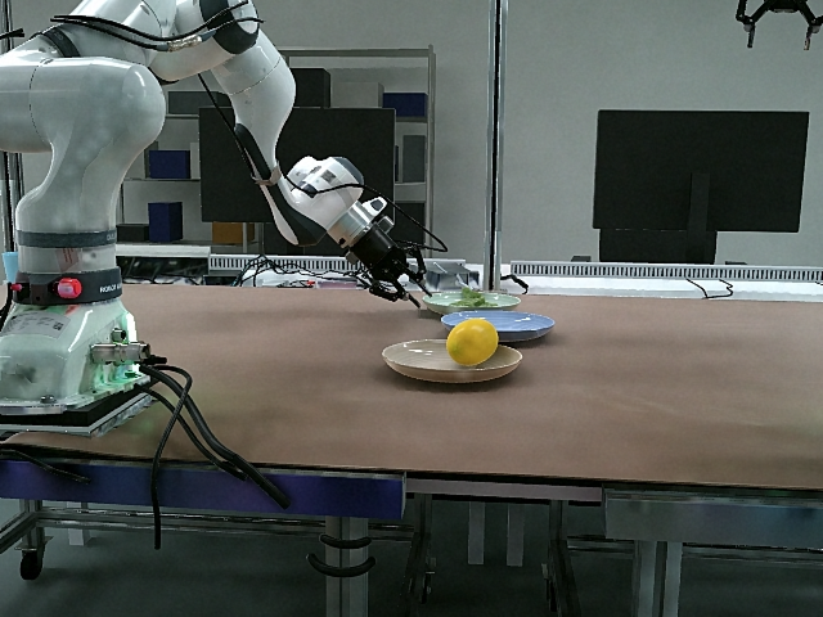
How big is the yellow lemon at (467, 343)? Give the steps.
Physical size ≈ 8.0 cm
Endpoints: (448, 353), (496, 330)
Size in the image = √((496 - 448)² + (353 - 330)²) = 53 px
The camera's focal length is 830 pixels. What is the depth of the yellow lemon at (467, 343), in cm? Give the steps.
Depth = focal length × physical size / size in the image = 830 × 8.0 / 53 = 125.3 cm
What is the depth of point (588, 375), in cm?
118.7
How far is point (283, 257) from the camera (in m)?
2.435
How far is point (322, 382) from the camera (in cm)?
113.2
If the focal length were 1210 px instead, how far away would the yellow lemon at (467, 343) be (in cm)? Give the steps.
Depth = focal length × physical size / size in the image = 1210 × 8.0 / 53 = 182.6 cm
